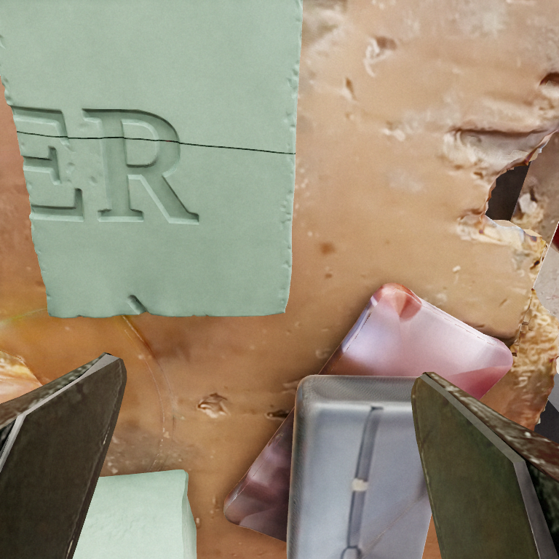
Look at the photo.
Give me the range from the camera to the surface at 522,212. In centimetres, please. Answer in JSON.
Answer:
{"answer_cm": 24.8}
Work out how far the surface at 65,265 is from the camera's viewpoint. In centimetres, please. Answer in JSON.
Answer:
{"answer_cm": 14.9}
What's the distance to the surface at 239,274 from the camera position? In centimetres, please. Answer in JSON.
Answer:
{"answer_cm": 15.2}
Which one is farther, camera-wise: the surface at 74,197 or the surface at 531,260? Answer in JSON.
Answer:
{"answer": "surface at 531,260"}
